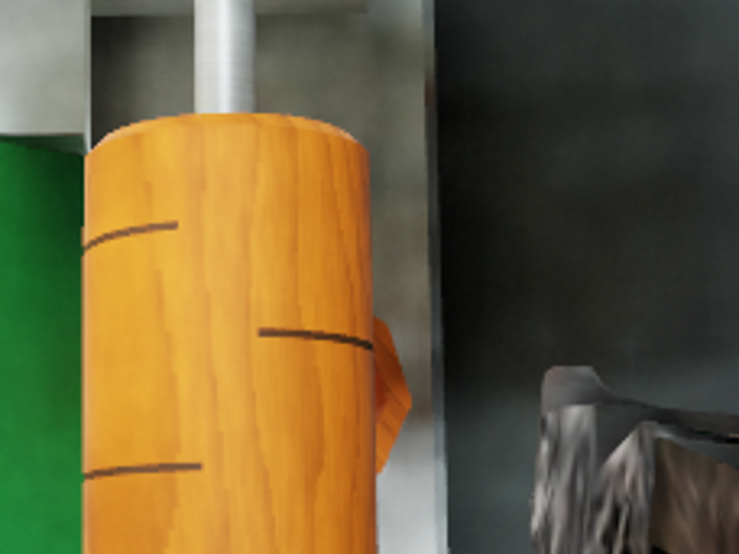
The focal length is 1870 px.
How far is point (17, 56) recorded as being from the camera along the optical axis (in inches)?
9.99

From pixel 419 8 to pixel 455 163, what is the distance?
0.027 m

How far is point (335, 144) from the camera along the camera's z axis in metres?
0.175

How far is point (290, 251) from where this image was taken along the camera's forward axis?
16.9 cm

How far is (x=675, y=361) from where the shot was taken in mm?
298

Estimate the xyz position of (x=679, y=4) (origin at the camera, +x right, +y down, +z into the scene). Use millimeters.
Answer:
(49, -43, 309)

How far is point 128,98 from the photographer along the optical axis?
27.9 centimetres

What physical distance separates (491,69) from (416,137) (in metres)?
0.027

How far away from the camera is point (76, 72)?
0.834ft

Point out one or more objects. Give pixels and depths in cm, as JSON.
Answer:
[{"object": "carrot", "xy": [199, 238], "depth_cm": 16.8}]

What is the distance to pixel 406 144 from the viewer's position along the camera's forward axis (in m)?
0.283

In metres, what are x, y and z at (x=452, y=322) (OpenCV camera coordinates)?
(0.013, 0.007, 0.295)

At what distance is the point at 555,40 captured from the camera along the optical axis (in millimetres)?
306
